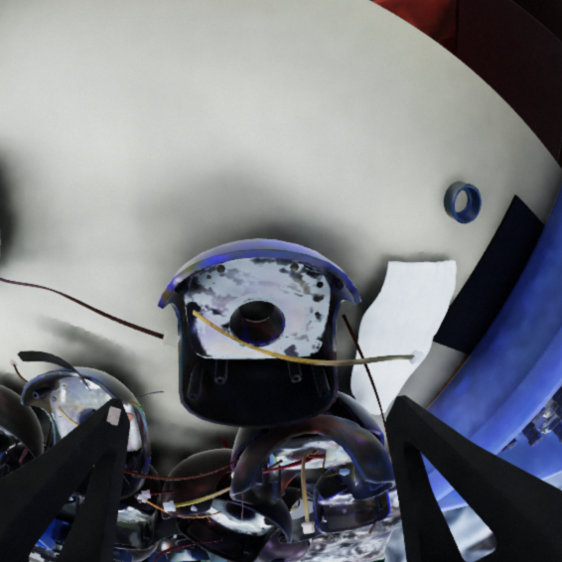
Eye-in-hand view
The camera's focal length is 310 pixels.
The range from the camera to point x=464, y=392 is 6.6 in.
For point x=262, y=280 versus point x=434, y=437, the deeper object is point x=262, y=280.
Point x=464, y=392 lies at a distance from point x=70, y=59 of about 10.9 in.
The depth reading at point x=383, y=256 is 5.6 in.
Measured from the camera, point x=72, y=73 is 3.4 in away.
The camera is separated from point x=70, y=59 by 3.3 in.
